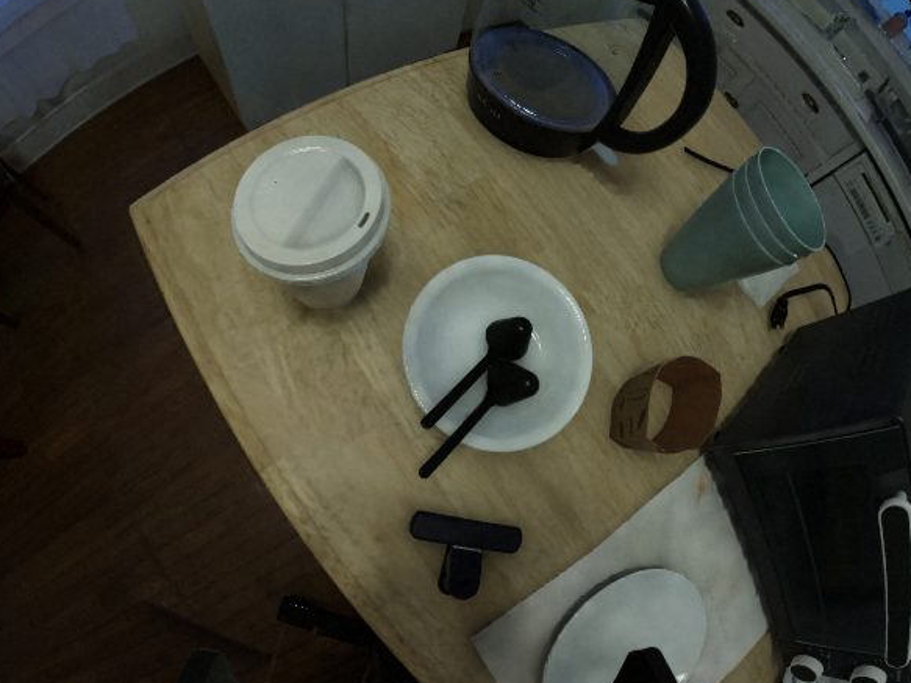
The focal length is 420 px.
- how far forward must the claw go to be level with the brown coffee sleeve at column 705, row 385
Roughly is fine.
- roughly 9 inches
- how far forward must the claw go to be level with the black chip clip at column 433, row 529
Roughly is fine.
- roughly 7 inches
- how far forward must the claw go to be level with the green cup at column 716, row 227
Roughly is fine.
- roughly 8 inches
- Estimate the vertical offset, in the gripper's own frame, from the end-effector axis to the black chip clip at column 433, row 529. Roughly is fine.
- down: 4 inches
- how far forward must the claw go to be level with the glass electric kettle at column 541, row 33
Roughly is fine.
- roughly 8 inches
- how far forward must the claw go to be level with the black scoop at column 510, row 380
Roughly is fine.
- roughly 8 inches
